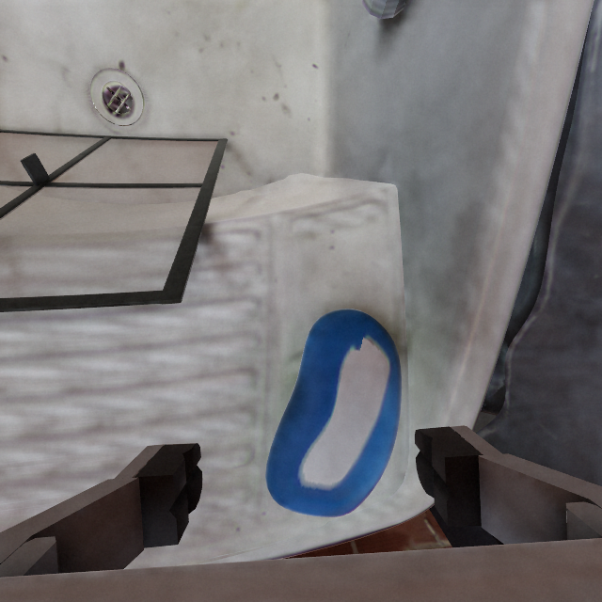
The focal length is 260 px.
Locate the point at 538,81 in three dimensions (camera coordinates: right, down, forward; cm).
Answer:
(9.1, -8.4, 10.1)

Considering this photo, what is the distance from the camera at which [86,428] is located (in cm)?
15.7

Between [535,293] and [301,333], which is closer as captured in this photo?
[301,333]

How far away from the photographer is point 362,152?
0.232m

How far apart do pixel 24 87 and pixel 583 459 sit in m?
0.701

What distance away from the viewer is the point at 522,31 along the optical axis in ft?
0.327

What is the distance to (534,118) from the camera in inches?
4.16

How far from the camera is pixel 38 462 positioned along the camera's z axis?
0.150 meters

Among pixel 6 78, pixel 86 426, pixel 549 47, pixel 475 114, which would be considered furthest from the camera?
pixel 6 78

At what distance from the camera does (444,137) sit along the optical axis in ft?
0.463

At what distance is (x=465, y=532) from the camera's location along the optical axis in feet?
1.785

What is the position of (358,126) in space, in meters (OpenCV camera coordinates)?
(0.051, -0.155, 0.235)

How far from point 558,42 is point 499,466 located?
0.481 feet

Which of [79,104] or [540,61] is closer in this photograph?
[540,61]

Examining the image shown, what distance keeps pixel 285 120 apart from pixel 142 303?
0.946 feet

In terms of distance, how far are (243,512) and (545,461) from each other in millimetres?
355

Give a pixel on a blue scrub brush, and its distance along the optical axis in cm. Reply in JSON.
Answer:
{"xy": [313, 476], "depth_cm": 12.5}

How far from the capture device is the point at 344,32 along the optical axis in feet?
0.808
